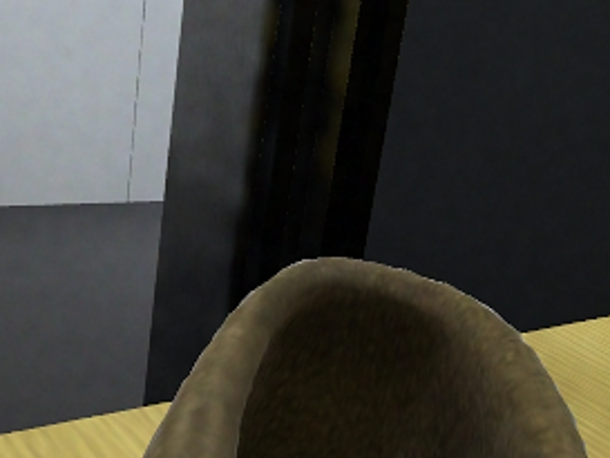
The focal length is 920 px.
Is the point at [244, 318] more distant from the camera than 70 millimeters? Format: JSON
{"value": true}
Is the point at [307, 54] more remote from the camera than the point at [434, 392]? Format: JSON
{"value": true}
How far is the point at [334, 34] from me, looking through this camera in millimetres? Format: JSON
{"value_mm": 557}
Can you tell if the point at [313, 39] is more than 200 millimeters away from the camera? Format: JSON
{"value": true}
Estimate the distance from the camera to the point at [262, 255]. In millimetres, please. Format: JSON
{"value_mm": 570}
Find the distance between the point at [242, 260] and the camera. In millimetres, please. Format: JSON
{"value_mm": 581}
